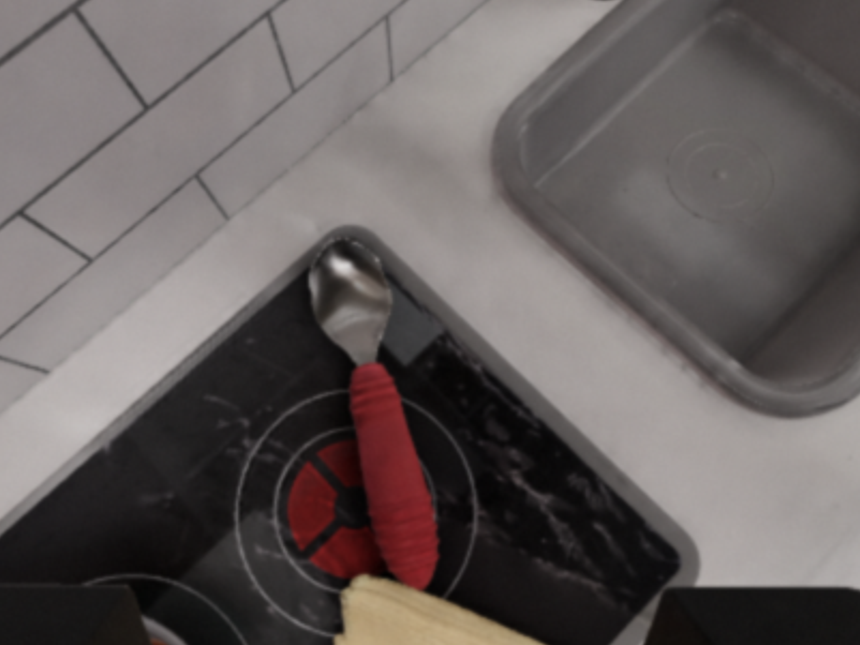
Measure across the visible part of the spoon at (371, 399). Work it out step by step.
Real size: about 13.5 cm
Edge pixels: (339, 235), (408, 586)
Size in pixels = sqrt((408 - 339)^2 + (586 - 235)^2) = 358 px
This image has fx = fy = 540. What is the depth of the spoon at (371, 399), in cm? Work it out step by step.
Distance = focal length * real size / size in pixels = 540 * 13.5 / 358 = 20.4 cm
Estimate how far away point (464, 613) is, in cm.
19.0
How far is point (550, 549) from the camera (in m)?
0.200
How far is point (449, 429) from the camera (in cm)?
21.1
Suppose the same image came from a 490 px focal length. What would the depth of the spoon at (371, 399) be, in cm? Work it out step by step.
Distance = focal length * real size / size in pixels = 490 * 13.5 / 358 = 18.5 cm
